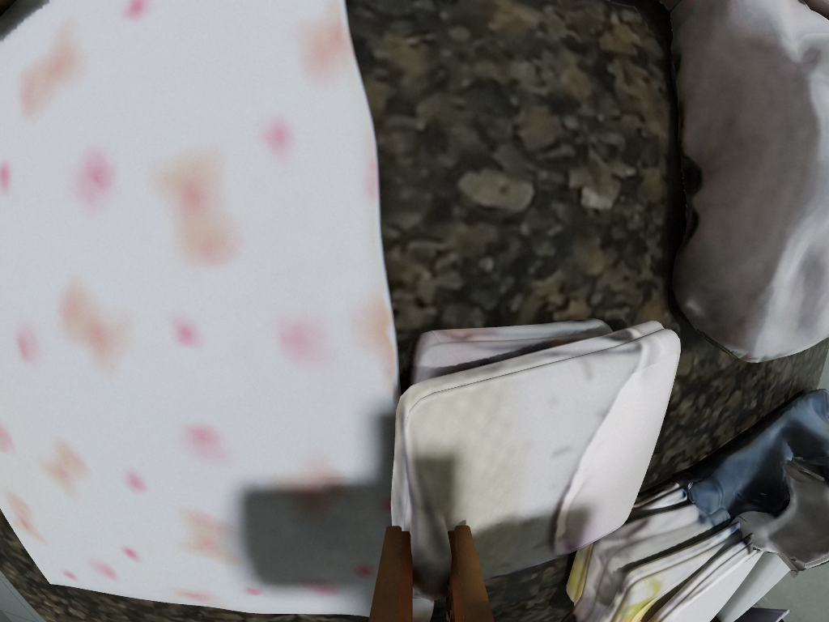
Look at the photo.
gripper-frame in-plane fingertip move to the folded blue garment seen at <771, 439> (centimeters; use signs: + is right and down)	(27.1, 6.4)
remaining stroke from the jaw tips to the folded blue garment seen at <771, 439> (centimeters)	9.2
